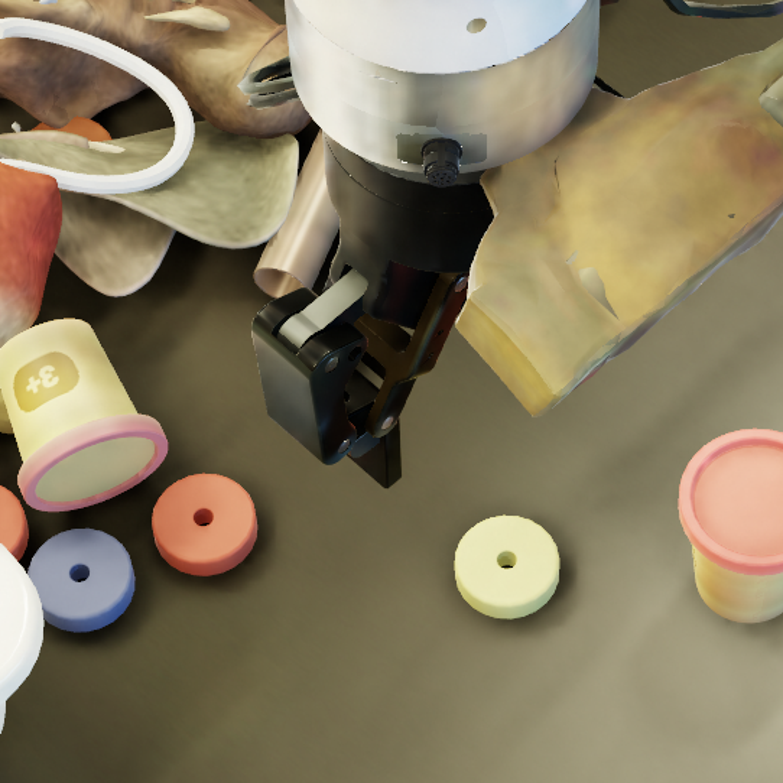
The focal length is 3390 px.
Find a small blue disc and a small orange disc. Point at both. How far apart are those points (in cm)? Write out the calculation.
Small blue disc: pixel (55, 591), depth ~ 119.1 cm
Small orange disc: pixel (176, 530), depth ~ 120.4 cm
Offset in the image plane ~ 4.6 cm
Depth offset = 120.4 - 119.1 = 1.3 cm
Straight-line distance = sqrt(offset in the image plane**2 + depth offset**2) = sqrt(4.6**2 + 1.3**2) = 4.8 cm
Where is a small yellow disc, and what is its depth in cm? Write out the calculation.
Location: (510, 541)
Edges: (455, 567), (559, 567)
Apparent size = 559 - 455 = 104 px
True size ~ 3.7 cm
Distance = focal length * true size / apparent size = 3390 * 3.7 / 104 = 120.6 cm
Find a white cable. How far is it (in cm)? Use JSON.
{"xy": [185, 117], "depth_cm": 127.1}
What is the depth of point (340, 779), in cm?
116.7
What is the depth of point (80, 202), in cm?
125.9
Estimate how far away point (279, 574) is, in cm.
120.8
